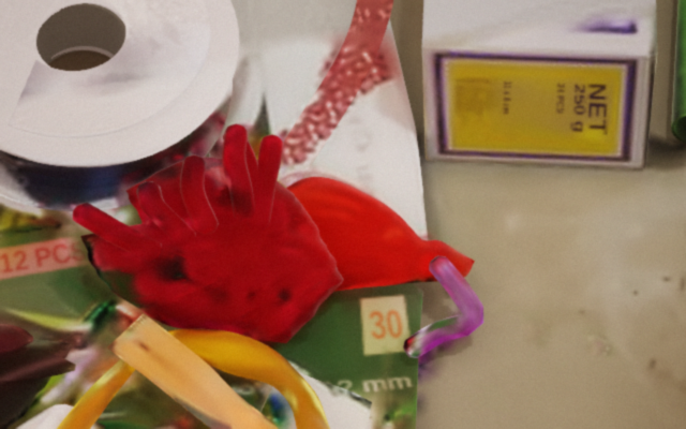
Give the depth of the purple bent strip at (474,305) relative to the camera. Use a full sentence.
Measured from the camera, the purple bent strip at (474,305) is 823 mm away.
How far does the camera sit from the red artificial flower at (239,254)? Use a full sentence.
The red artificial flower at (239,254) lies at roughly 819 mm from the camera.
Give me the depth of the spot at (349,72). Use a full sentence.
The camera is separated from the spot at (349,72) by 905 mm.
